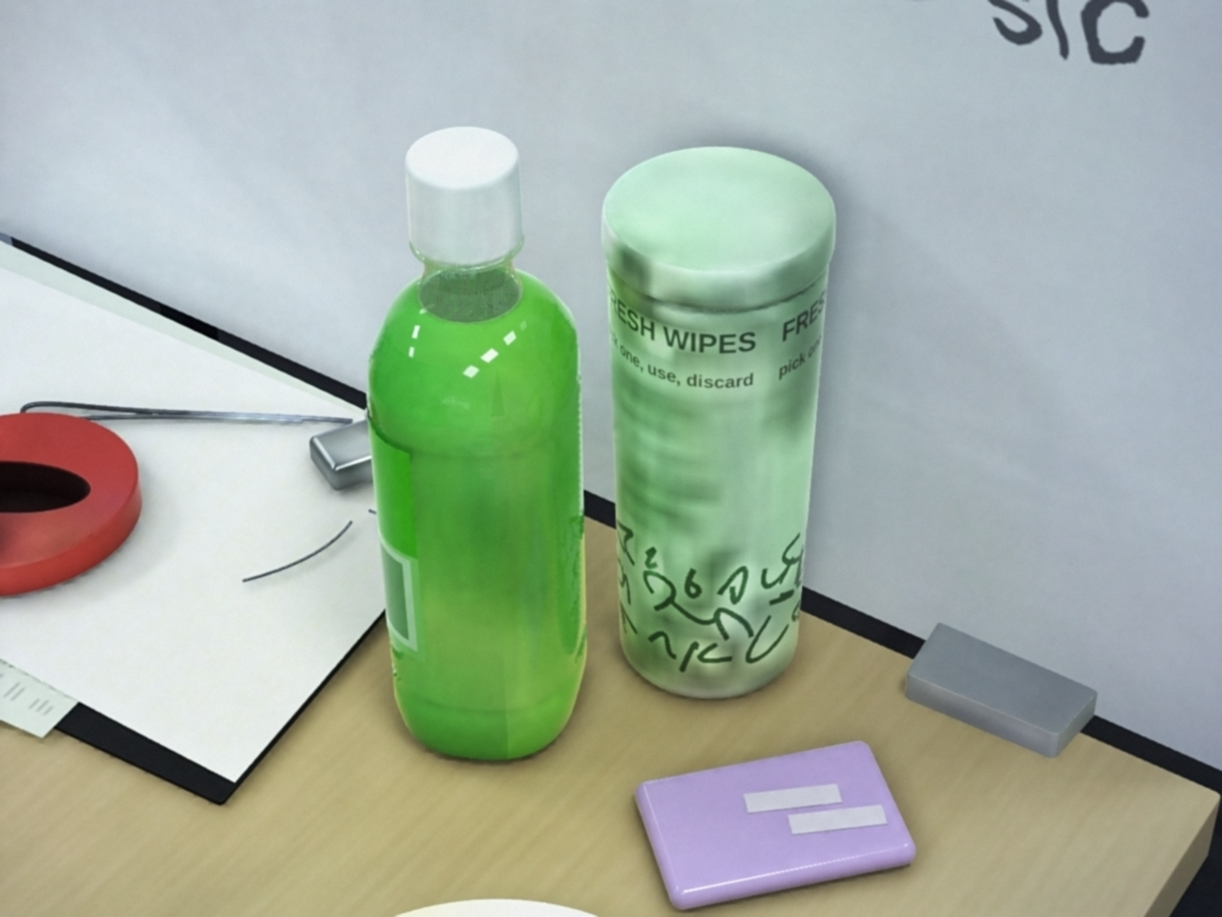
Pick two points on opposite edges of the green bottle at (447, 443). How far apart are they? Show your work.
Physical size ≈ 6.5 cm
Edge pixels: (370, 445), (582, 441)
Apparent size = √((582 - 370)² + (445 - 441)²) = 212 px
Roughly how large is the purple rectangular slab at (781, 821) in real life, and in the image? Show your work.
Physical size ≈ 7.8 cm
Edge pixels: (652, 847), (893, 799)
Apparent size = √((893 - 652)² + (847 - 799)²) = 246 px
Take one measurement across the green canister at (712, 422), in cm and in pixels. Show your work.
Physical size ≈ 6.3 cm
Edge pixels: (612, 422), (815, 422)
Apparent size = 815 - 612 = 203 px
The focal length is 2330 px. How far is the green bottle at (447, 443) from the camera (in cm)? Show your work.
Distance from the camera = focal length · physical size / apparent size = 2330 · 6.5 / 212 = 71.4 cm
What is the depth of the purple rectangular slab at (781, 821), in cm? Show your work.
Distance from the camera = focal length · physical size / apparent size = 2330 · 7.8 / 246 = 73.9 cm
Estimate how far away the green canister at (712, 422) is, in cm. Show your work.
Distance from the camera = focal length · physical size / apparent size = 2330 · 6.3 / 203 = 72.3 cm
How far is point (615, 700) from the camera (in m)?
0.777
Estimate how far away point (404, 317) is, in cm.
67.5
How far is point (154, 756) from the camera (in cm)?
75.5
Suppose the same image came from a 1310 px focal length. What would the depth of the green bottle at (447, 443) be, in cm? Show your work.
Distance from the camera = focal length · physical size / apparent size = 1310 · 6.5 / 212 = 40.2 cm
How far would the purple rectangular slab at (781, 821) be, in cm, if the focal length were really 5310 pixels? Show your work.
Distance from the camera = focal length · physical size / apparent size = 5310 · 7.8 / 246 = 168.4 cm
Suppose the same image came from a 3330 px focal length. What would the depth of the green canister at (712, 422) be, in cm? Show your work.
Distance from the camera = focal length · physical size / apparent size = 3330 · 6.3 / 203 = 103.3 cm
